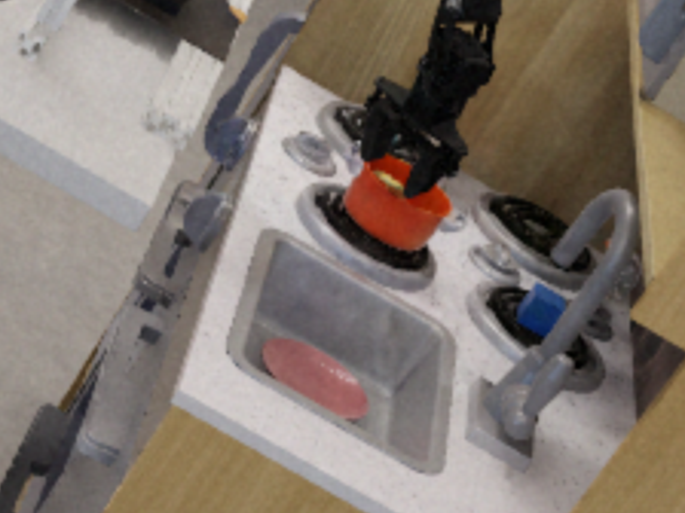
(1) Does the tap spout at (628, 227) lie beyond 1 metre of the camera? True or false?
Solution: True.
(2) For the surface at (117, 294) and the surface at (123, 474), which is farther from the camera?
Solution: surface at (117, 294)
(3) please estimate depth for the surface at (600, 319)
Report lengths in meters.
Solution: 2.22
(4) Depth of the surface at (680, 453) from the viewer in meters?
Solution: 1.71
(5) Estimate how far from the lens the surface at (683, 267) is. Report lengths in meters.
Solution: 1.66
